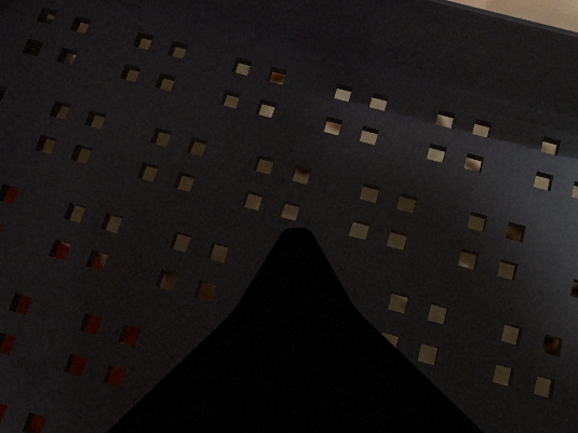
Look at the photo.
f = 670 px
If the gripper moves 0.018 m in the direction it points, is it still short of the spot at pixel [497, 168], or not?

Yes

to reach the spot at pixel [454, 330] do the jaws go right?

Yes

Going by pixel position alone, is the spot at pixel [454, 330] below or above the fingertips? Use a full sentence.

The spot at pixel [454, 330] appears below the fingertips in the picture.

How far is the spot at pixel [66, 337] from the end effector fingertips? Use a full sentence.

The spot at pixel [66, 337] sits 0.058 m from the gripper's fingertips.

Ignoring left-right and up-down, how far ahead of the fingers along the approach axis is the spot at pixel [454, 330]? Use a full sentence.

Counting only the direction the gripper points, the spot at pixel [454, 330] is ahead of the jaw tips by 0.006 m.

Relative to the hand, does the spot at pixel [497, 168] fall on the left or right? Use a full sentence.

In this image, the spot at pixel [497, 168] sits on the gripper's right.

